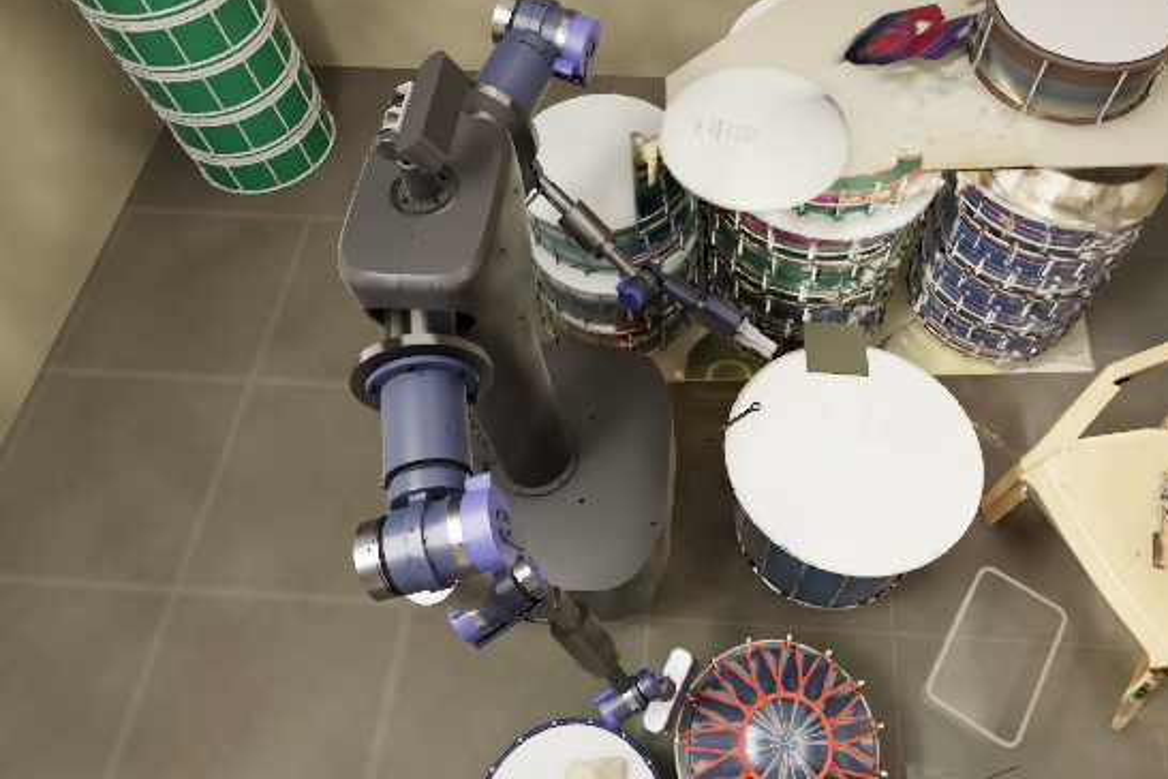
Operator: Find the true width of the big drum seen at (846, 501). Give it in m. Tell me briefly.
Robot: Edge to edge, the big drum seen at (846, 501) spans 0.53 m.
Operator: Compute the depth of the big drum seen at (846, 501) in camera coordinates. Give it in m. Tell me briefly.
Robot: The big drum seen at (846, 501) sits 1.73 m from the camera.
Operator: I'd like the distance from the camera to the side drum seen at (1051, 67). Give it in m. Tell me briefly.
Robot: The side drum seen at (1051, 67) lies at roughly 1.64 m from the camera.
